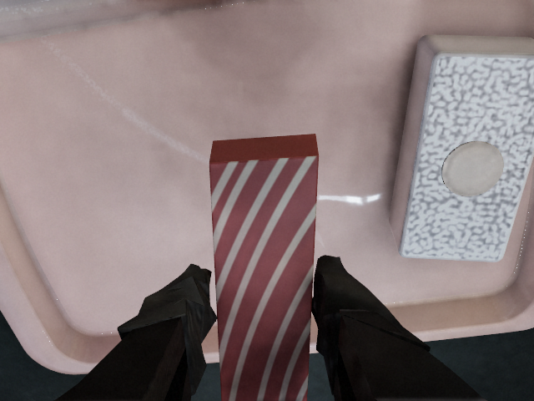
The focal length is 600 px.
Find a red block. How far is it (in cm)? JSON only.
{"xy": [274, 259], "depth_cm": 14.5}
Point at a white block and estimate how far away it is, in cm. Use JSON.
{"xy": [447, 146], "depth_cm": 18.4}
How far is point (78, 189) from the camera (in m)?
0.218
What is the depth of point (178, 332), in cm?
12.8
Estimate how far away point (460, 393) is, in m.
0.103
